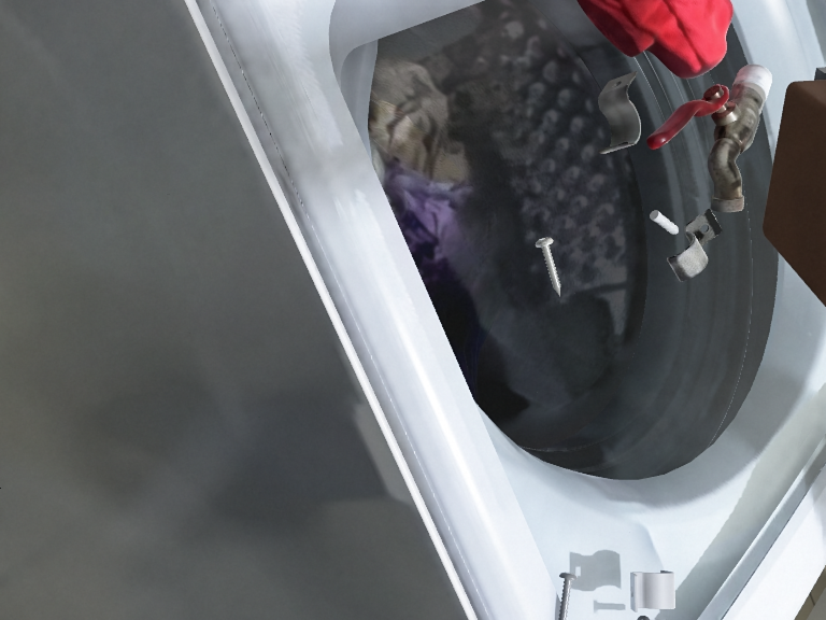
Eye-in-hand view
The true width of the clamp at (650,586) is 1.7 centimeters.
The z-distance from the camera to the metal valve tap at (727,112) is 55.2 centimeters.
